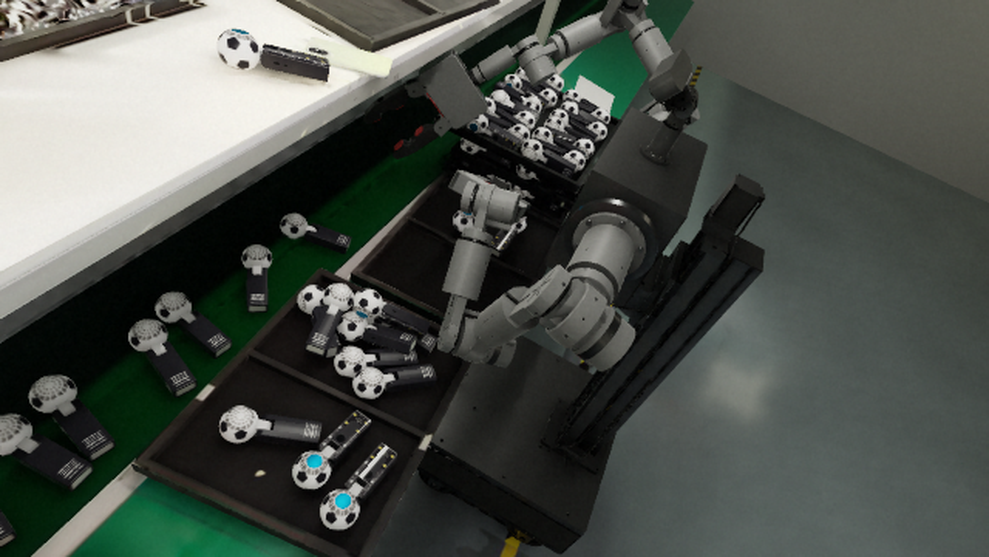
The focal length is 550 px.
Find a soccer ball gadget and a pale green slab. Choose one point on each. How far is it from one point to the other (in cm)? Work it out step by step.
Soccer ball gadget: pixel (241, 58), depth ≈ 88.2 cm
Pale green slab: pixel (319, 48), depth ≈ 102.6 cm
Offset in the image plane ≈ 10.9 cm
Depth offset = 102.6 - 88.2 = 14.4 cm
Total distance = sqrt(offset in the image plane^2 + depth offset^2) = sqrt(10.9^2 + 14.4^2) = 18.1 cm
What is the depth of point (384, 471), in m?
1.010
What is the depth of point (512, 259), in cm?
156.6
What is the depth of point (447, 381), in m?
1.224
